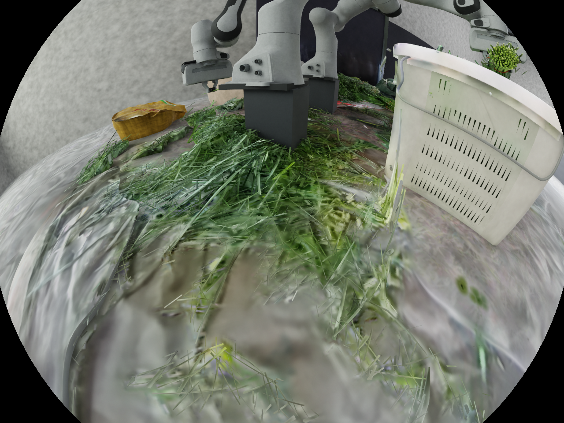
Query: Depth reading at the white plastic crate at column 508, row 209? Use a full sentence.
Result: Measured from the camera, the white plastic crate at column 508, row 209 is 236 millimetres away.
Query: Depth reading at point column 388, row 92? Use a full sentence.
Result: Measured from the camera, point column 388, row 92 is 1507 millimetres away.
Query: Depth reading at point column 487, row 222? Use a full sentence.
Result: Measured from the camera, point column 487, row 222 is 292 millimetres away.
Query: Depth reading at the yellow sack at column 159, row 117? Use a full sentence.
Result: Measured from the camera, the yellow sack at column 159, row 117 is 758 millimetres away.
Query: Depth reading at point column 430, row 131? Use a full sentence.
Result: Measured from the camera, point column 430, row 131 is 337 millimetres away.
